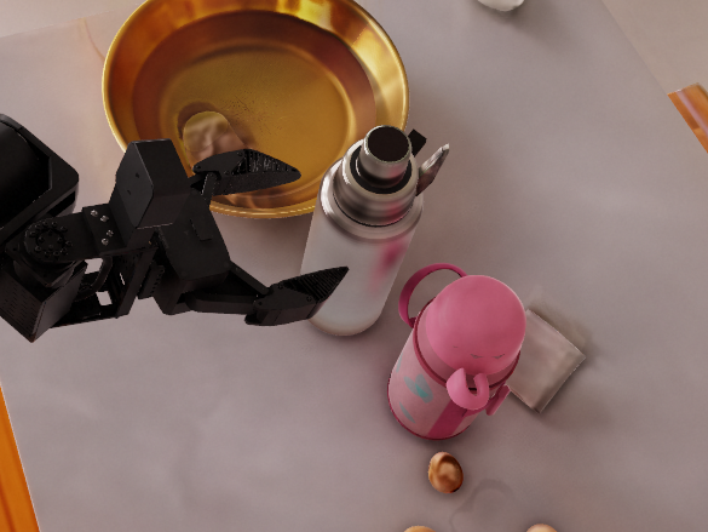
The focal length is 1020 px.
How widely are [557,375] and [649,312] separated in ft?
0.448

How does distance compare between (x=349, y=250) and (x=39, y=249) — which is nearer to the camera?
(x=39, y=249)

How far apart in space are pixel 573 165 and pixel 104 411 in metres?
0.566

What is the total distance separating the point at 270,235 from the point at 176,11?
267 mm

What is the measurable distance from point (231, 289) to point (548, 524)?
1.259 feet

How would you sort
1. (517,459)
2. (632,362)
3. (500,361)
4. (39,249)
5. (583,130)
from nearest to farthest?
1. (39,249)
2. (500,361)
3. (517,459)
4. (632,362)
5. (583,130)

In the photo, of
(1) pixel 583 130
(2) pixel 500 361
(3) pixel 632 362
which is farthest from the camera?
(1) pixel 583 130

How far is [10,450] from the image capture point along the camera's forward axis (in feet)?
3.966

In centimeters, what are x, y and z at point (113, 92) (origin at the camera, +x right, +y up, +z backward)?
(-24.1, 17.3, -100.0)

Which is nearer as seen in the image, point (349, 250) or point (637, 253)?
point (349, 250)

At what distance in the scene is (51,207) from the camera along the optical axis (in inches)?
28.46

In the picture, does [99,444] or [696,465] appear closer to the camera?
[99,444]

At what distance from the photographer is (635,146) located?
1159 millimetres

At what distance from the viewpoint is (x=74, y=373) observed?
945 millimetres

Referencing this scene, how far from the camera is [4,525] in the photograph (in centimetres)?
117.1

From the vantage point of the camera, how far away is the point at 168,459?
923mm

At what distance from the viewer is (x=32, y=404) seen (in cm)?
92.6

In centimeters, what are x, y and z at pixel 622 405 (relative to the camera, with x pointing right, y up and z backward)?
(25.9, -13.3, -101.4)

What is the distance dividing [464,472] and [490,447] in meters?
0.036

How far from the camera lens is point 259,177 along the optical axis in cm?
84.3

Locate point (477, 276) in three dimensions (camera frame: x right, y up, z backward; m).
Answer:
(0.098, -0.008, -0.825)

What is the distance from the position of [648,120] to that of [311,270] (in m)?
0.484

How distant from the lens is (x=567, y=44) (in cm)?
121.3
